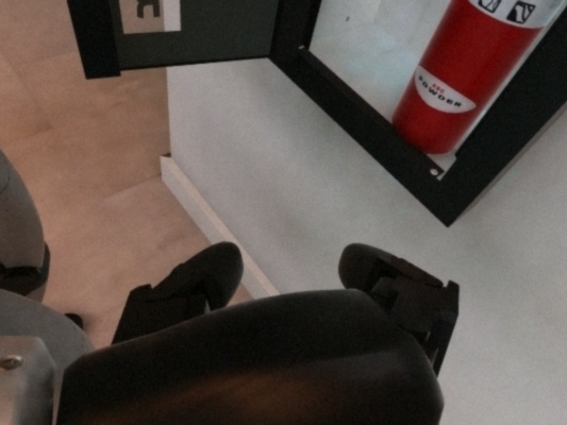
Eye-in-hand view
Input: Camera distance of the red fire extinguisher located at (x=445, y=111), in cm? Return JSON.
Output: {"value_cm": 37.4}
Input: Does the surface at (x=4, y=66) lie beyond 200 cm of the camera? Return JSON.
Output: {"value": false}
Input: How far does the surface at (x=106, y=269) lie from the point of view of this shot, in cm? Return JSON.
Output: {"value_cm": 100.9}
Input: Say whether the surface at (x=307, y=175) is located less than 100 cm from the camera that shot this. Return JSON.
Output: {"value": true}
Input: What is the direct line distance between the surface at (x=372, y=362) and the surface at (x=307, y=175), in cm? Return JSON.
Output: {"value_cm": 56.8}
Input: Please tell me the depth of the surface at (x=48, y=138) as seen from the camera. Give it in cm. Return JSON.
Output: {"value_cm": 119.5}
